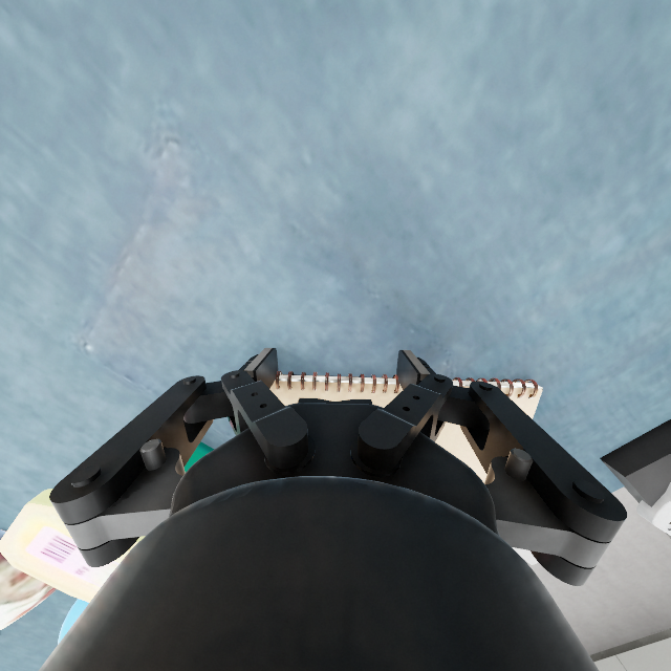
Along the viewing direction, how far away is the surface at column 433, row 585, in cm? 1.9 centimeters
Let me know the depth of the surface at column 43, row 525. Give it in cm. 10.7 centimeters
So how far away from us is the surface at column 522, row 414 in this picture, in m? 0.078 meters
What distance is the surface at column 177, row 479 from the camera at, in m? 0.061 meters
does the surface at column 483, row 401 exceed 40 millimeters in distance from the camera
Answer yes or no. Yes
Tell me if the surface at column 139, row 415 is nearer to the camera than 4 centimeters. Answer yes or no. No
